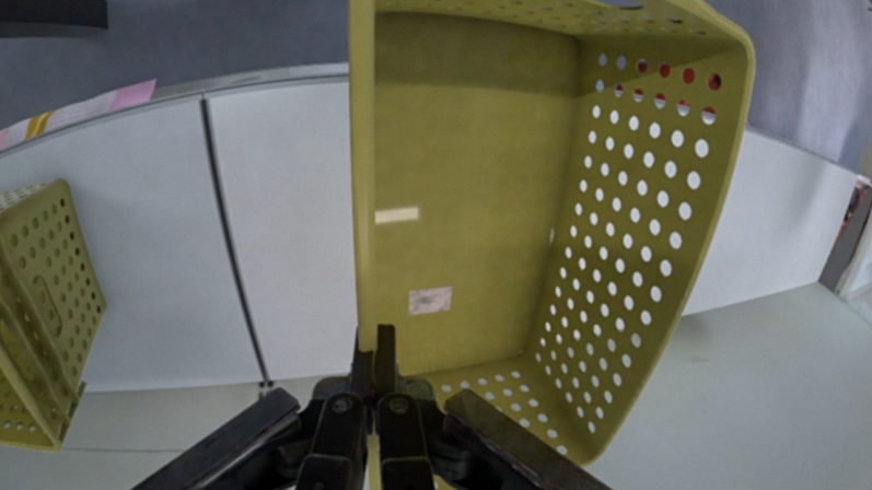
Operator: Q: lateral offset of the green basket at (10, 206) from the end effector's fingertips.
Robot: Left: 25 cm.
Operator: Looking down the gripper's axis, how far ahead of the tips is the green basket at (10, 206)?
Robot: ~6 cm.
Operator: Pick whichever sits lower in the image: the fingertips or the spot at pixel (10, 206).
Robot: The fingertips.
